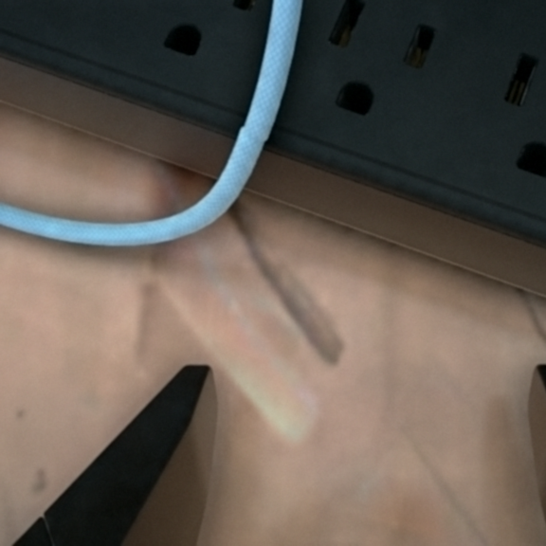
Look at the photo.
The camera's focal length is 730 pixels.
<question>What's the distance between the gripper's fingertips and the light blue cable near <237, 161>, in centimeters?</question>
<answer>About 4.1 cm</answer>
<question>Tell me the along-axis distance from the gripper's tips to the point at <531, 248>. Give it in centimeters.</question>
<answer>About 1.1 cm</answer>
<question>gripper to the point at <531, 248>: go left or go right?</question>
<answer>Right</answer>
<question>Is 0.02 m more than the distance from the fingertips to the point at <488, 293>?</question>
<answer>No</answer>
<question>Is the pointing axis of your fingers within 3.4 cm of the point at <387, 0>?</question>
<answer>No</answer>
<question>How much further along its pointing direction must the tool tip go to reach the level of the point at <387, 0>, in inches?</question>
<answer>About 1.6 in</answer>
